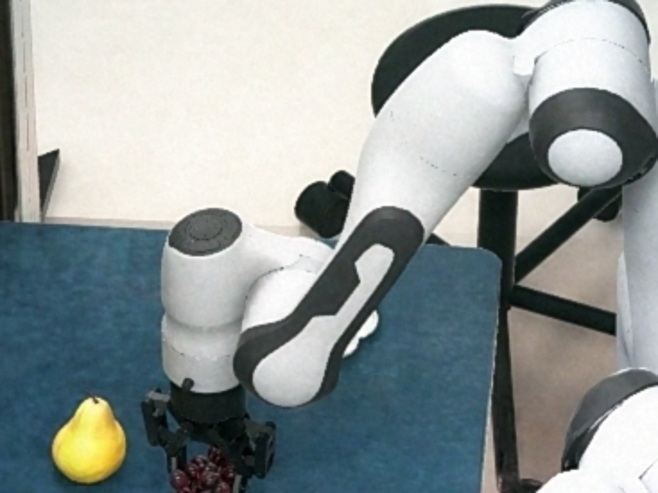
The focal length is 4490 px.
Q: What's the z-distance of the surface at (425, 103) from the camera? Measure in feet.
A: 13.4
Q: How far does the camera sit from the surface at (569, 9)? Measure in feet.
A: 13.5
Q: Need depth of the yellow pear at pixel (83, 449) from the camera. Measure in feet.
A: 15.0
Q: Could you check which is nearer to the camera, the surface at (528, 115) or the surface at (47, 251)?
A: surface at (528, 115)
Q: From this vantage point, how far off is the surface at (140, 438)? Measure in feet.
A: 15.3
